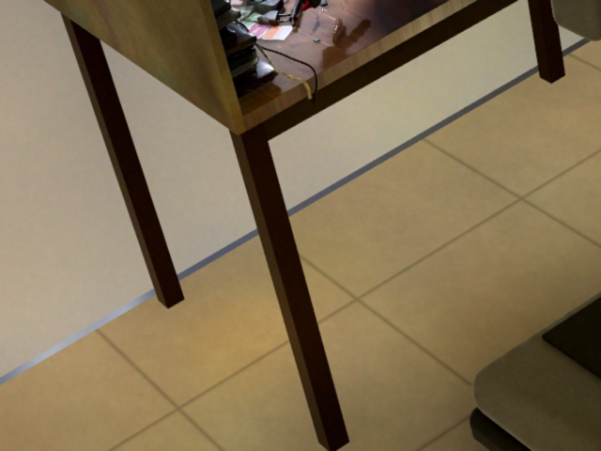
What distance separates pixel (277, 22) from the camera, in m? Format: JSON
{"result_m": 2.66}
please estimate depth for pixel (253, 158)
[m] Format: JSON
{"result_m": 2.58}
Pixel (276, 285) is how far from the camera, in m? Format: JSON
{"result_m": 2.75}
